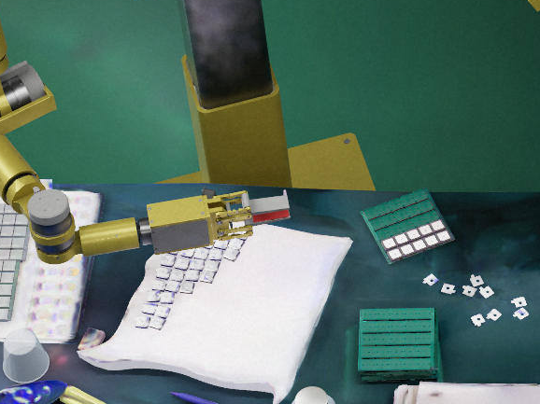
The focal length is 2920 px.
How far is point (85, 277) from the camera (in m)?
4.714
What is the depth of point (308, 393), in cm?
441.0
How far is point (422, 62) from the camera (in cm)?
599.5
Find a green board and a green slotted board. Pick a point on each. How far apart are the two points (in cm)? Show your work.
Green board: pixel (422, 342), depth ≈ 454.8 cm
Green slotted board: pixel (422, 237), depth ≈ 471.8 cm
Difference in the image plane ≈ 15.9 cm
Depth difference = 471.8 − 454.8 = 17.0 cm
Straight-line distance = √(difference in the image plane² + depth difference²) = √(15.9² + 17.0²) = 23.3 cm
